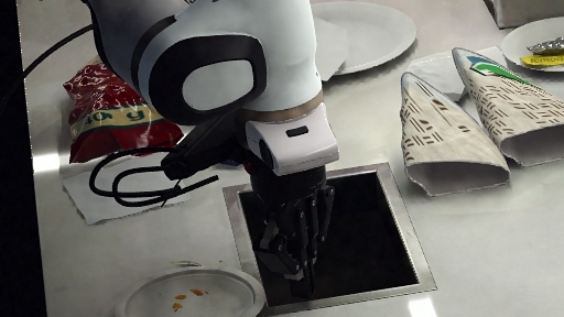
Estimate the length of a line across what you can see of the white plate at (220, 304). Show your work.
True size: about 15.1 cm
Opposite edges: (116, 305), (264, 305)
Size in pixels = 264 - 116 = 148 px
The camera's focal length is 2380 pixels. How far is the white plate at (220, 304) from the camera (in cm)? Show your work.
Depth = focal length * true size / size in pixels = 2380 * 15.1 / 148 = 242.8 cm
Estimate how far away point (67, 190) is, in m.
2.654
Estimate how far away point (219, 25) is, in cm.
218.4
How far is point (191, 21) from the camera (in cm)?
218.5
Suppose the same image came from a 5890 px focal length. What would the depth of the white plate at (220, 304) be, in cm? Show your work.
Depth = focal length * true size / size in pixels = 5890 * 15.1 / 148 = 600.9 cm
